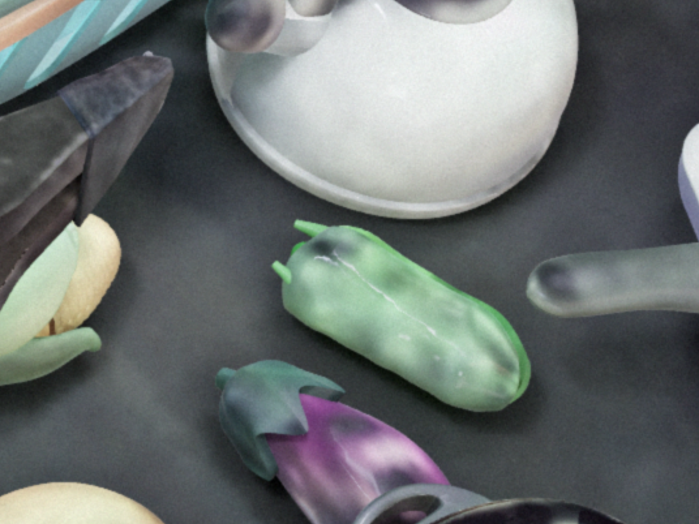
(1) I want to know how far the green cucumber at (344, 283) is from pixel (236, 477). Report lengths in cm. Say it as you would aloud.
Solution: Seven centimetres.
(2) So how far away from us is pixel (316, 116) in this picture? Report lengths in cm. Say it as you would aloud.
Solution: Eighty-eight centimetres.
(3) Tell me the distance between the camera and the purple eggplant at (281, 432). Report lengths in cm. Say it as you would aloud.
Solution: Eighty-two centimetres.
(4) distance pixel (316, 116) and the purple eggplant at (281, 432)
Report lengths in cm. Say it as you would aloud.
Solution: Eleven centimetres.
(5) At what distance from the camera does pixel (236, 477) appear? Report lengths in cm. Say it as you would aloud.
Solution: Eighty-four centimetres.
